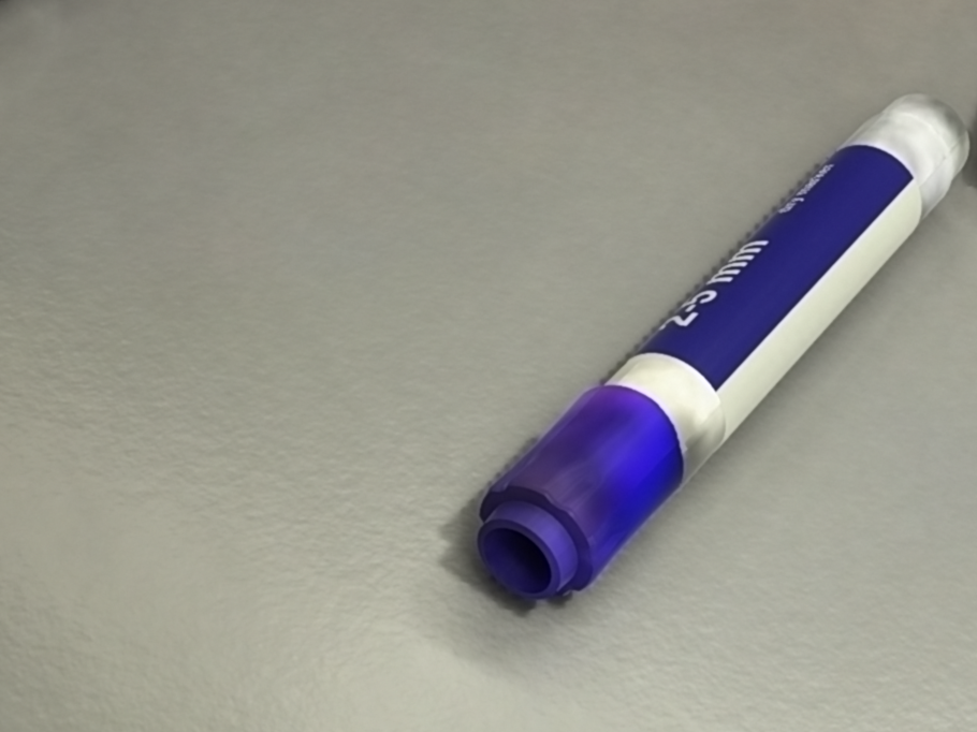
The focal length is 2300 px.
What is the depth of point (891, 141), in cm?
36.5
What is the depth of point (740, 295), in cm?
33.2
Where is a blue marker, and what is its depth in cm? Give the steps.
Pixel: (866, 207)
Edge pixels: (747, 240), (833, 319)
Span in the image = √((833 - 747)² + (319 - 240)²) = 117 px
True span ≈ 1.8 cm
Distance = focal length × true span / span in the image = 2300 × 1.8 / 117 = 35.4 cm
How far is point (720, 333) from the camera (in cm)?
32.5
